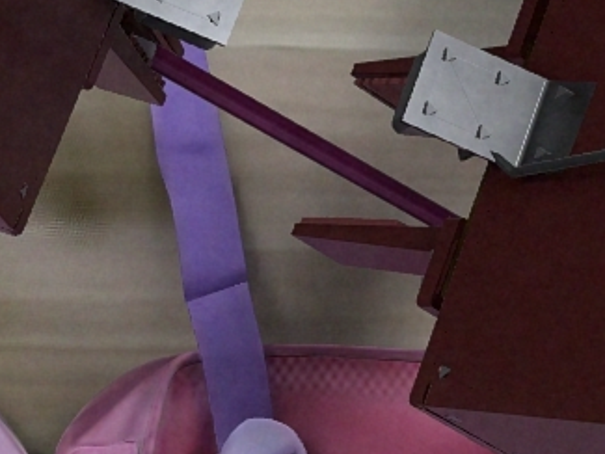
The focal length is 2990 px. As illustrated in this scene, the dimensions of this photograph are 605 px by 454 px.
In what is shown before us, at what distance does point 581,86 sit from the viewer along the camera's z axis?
79.4 cm

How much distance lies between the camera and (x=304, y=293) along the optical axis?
1.149m

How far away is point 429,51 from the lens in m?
0.795

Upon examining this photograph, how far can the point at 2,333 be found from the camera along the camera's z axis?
45.05 inches

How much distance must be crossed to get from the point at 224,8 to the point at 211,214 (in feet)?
1.128

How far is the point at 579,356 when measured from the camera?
752mm

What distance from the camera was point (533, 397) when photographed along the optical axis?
0.758m

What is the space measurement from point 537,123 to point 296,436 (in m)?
0.297

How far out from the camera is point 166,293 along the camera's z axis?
114.9cm

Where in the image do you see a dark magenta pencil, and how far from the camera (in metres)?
(365, 175), 0.923 metres

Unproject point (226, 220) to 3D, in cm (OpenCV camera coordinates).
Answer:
(-2.9, -0.2, 113.6)

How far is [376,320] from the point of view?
1146 millimetres

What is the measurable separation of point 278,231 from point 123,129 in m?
0.073

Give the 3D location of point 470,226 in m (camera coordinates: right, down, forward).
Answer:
(0.045, 0.000, 0.805)
